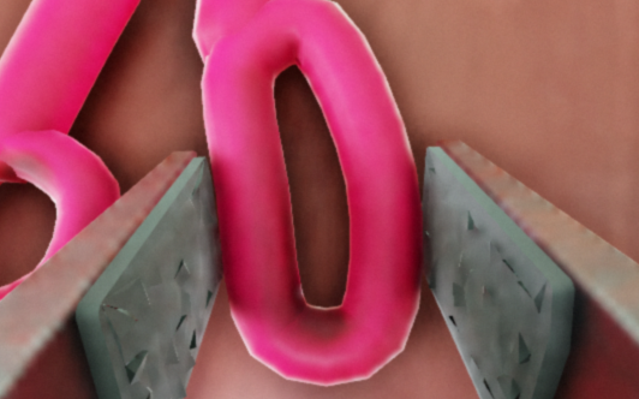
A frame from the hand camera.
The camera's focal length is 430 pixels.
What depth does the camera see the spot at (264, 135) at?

about 7.5 centimetres

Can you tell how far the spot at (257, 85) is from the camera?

about 7.6 centimetres

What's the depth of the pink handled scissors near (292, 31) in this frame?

about 7.8 centimetres

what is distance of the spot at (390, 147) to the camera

about 7.5 centimetres

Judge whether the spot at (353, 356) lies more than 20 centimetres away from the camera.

no

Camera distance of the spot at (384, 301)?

about 7.1 centimetres

